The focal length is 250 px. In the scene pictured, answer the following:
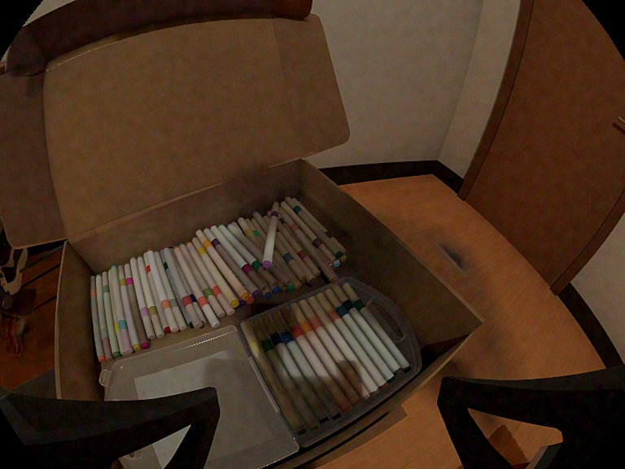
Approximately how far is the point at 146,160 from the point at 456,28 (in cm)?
163.1

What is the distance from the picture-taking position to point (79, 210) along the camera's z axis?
20.3 centimetres

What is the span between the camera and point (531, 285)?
3.102ft

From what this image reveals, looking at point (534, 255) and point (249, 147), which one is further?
point (534, 255)

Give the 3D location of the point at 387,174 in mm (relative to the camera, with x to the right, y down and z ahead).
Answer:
(474, -377, 1471)

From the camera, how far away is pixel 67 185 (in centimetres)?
18.8

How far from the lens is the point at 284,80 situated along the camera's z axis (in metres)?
0.301

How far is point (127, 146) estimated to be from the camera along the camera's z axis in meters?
0.224

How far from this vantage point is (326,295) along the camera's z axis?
276mm

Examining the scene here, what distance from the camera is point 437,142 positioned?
1478 millimetres

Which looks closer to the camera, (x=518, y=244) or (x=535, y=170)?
(x=535, y=170)

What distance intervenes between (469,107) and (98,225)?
1.832 m

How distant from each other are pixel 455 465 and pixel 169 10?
115.8 centimetres

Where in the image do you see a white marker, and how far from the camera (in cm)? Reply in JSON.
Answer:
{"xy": [298, 333], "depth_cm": 23.4}

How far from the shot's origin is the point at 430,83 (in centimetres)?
111.4

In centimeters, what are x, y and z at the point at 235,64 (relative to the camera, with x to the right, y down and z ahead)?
(-10.4, -22.9, 26.6)

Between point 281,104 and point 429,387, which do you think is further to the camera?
point 429,387

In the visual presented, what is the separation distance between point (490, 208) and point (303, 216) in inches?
58.82
